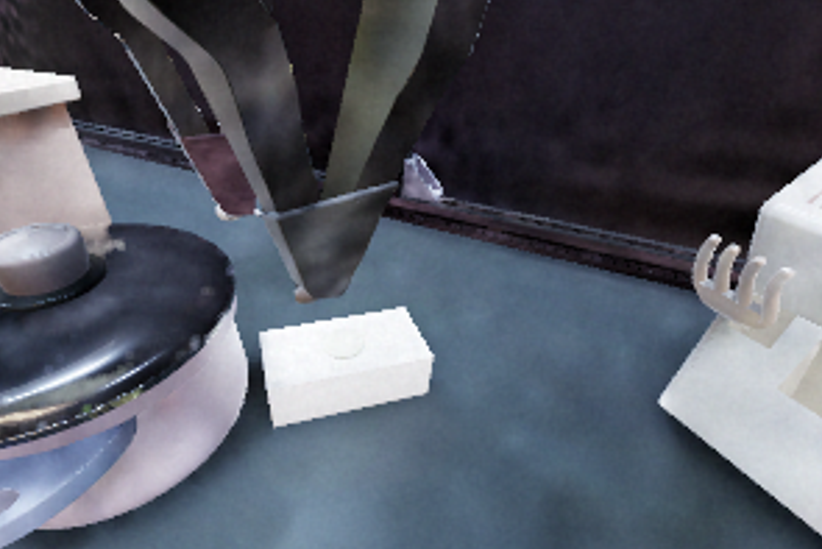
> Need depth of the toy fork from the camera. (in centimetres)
11.2 cm
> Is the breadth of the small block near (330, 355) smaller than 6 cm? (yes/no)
Yes
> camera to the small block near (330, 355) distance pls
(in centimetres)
17.5 cm
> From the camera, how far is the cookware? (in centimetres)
11.4 cm
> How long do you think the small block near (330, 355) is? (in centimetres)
6.9 cm
